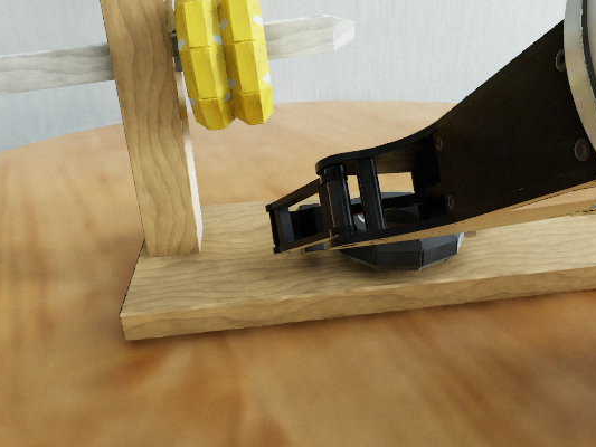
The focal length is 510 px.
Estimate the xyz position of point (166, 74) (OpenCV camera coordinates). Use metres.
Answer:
(-0.049, -0.055, 0.189)

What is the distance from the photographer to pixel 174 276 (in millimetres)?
203

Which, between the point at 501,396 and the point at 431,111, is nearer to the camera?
the point at 501,396

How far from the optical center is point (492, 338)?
0.588 feet

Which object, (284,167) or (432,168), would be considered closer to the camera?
(432,168)

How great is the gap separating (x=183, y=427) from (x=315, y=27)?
14.6 cm

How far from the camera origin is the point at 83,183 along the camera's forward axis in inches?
13.74

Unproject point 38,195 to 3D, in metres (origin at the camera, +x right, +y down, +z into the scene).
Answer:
(-0.169, -0.019, 0.333)

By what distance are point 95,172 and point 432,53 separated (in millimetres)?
406

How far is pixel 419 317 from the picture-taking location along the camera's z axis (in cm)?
19.2

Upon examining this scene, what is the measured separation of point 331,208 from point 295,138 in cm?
29.3

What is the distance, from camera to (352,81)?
1.916 ft

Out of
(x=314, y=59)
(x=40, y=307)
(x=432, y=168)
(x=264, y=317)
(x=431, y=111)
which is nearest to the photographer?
(x=432, y=168)

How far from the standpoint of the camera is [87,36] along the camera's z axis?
0.508 meters

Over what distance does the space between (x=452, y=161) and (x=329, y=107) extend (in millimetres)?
429

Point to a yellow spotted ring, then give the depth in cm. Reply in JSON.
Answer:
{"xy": [242, 56], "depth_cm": 17.5}

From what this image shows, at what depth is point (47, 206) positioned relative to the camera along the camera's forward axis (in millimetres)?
314

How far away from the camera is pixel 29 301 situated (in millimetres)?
215
